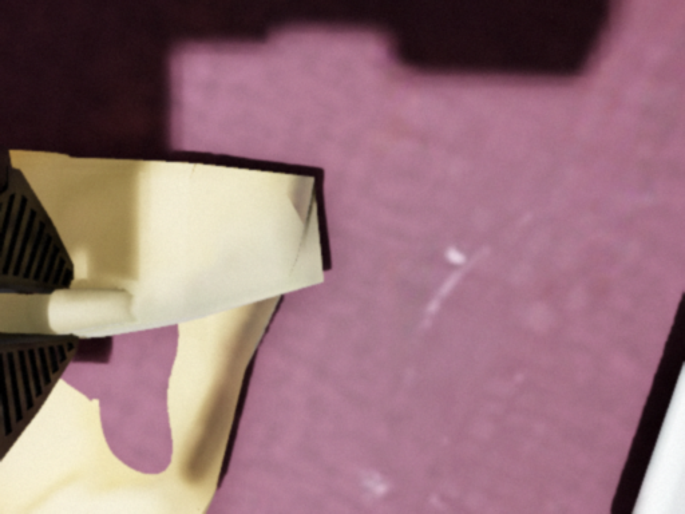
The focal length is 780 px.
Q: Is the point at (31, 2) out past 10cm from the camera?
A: Yes.
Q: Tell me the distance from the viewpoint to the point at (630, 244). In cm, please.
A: 21.2cm.
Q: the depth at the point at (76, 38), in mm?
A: 215mm.
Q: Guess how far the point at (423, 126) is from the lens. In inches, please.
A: 8.3in.
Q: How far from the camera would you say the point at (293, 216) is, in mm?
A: 201mm.
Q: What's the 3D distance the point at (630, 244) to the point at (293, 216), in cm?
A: 9.1cm.
